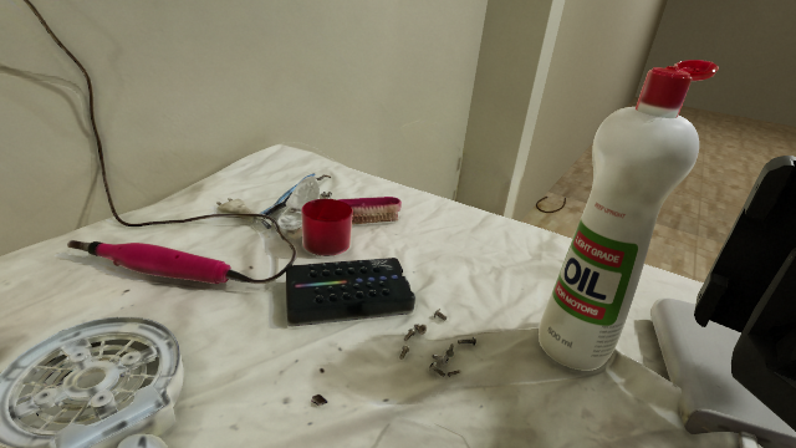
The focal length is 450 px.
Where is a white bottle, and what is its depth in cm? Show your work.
Pixel: (581, 334)
Edges: (554, 359), (658, 117)
Size in pixels = sqrt((658 - 554)**2 + (359 - 117)**2) = 263 px
Real size ~ 20.5 cm
Depth = focal length * real size / size in pixels = 450 * 20.5 / 263 = 35.1 cm
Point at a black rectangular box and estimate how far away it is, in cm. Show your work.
Pixel: (327, 281)
Edges: (286, 296), (410, 284)
Size in pixels = sqrt((410 - 286)**2 + (296 - 284)**2) = 125 px
Real size ~ 11.5 cm
Depth = focal length * real size / size in pixels = 450 * 11.5 / 125 = 41.4 cm
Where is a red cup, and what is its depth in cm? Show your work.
Pixel: (326, 217)
Edges: (302, 227), (351, 227)
Size in pixels = 351 - 302 = 49 px
Real size ~ 5.3 cm
Depth = focal length * real size / size in pixels = 450 * 5.3 / 49 = 48.7 cm
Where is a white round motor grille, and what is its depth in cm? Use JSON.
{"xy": [153, 421], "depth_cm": 28.2}
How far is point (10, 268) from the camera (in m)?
0.426
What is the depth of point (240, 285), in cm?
43.5
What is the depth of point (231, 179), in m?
0.644
